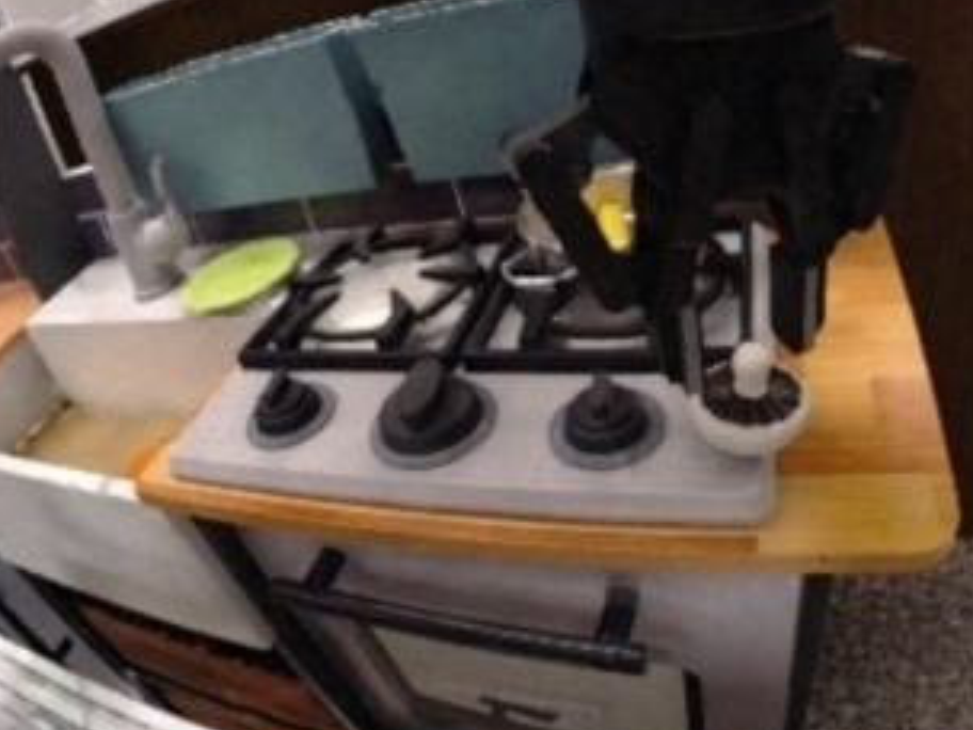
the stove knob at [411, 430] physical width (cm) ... 4.6
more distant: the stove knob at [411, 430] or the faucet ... faucet
